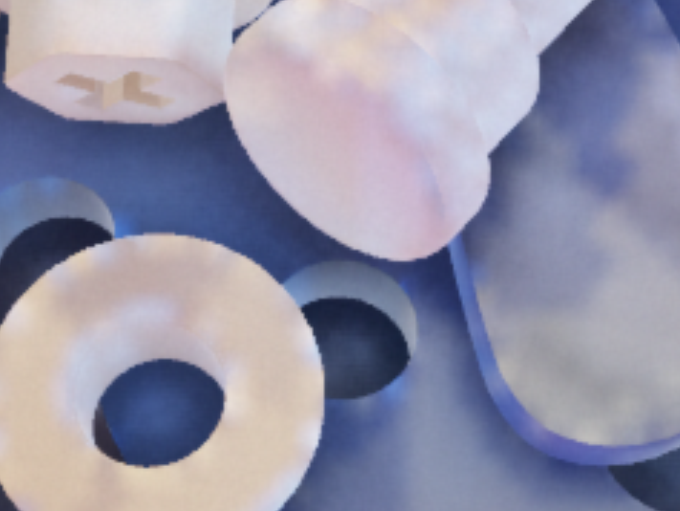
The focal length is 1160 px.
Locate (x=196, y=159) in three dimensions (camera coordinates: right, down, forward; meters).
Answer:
(-0.016, -0.011, 0.131)

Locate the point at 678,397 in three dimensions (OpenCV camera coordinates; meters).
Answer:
(0.030, 0.013, 0.113)

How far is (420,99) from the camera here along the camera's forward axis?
0.324 feet

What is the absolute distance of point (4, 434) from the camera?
0.340 feet

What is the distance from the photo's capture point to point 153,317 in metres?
0.110

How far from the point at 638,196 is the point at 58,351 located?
59 mm

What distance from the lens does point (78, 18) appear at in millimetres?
110

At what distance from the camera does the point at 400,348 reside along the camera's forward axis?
0.456ft

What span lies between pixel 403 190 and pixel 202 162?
3.4 centimetres

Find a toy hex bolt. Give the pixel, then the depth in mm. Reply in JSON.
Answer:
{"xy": [98, 24], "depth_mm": 110}

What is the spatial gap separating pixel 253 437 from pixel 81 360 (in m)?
0.019

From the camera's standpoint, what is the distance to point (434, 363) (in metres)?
0.121

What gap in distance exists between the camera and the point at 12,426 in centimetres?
10.4

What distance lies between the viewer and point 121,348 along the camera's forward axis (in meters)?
0.114
